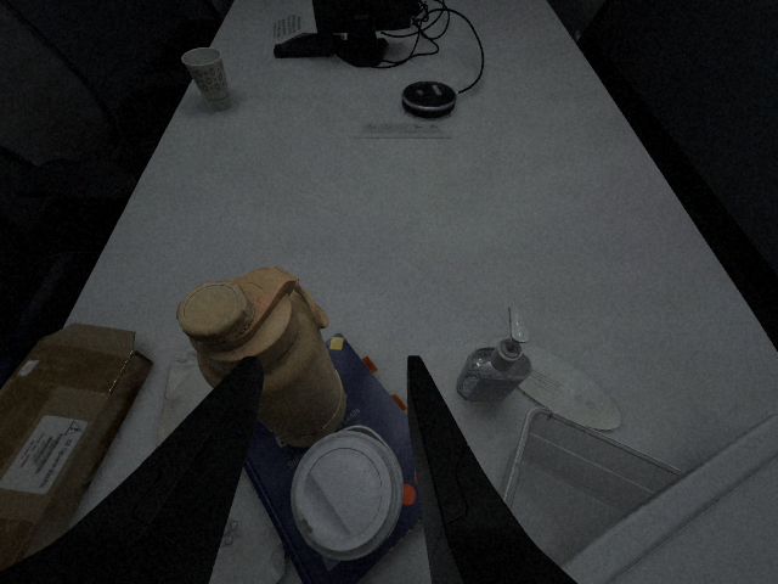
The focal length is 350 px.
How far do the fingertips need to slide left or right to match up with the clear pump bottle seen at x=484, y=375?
Right: 5.0in.
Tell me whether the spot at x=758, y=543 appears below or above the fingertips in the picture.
Below.
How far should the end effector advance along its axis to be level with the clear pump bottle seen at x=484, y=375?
6.3in.
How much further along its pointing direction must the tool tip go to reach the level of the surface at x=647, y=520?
0.9in.
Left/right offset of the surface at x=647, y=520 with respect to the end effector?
Right: 9.5in.
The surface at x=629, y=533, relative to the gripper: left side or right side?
Right.
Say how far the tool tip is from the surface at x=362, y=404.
13.2in.
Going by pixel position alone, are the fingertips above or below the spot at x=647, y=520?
Above.
